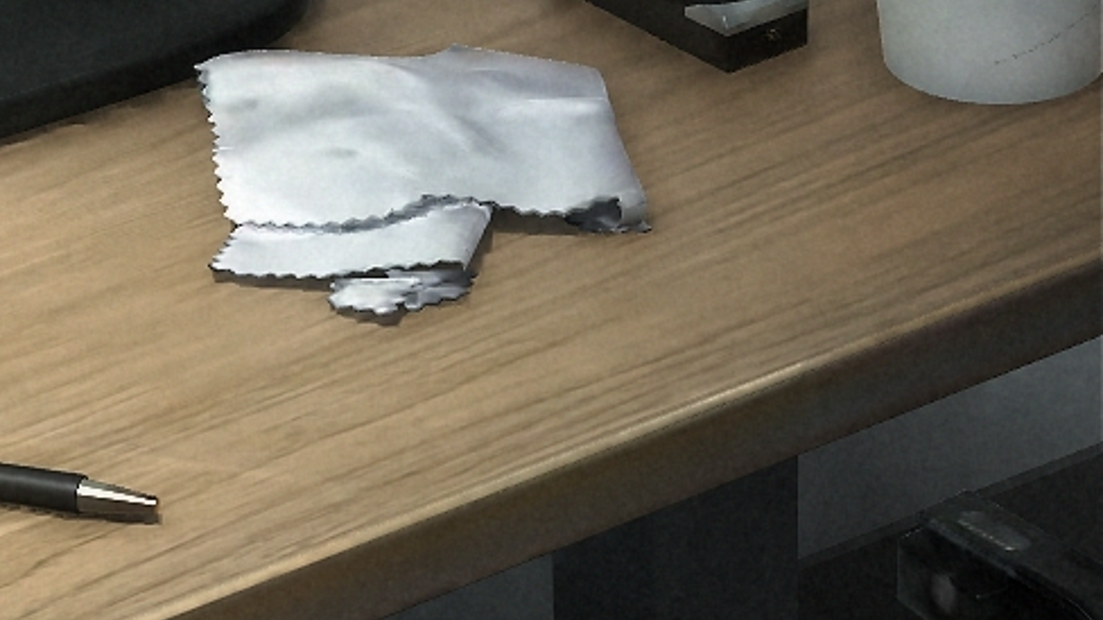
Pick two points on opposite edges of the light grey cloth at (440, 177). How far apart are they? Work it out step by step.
Real size: about 10.6 cm
Opposite edges: (216, 185), (634, 171)
Size in pixels = sqrt((634 - 216)^2 + (185 - 171)^2) = 418 px
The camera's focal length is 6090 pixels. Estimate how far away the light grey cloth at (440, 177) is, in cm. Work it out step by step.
Depth = focal length * real size / size in pixels = 6090 * 10.6 / 418 = 154.4 cm
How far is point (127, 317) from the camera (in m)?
1.506
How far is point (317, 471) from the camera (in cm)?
143.2
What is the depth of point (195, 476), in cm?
143.3
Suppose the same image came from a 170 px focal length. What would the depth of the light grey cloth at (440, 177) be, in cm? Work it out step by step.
Depth = focal length * real size / size in pixels = 170 * 10.6 / 418 = 4.3 cm
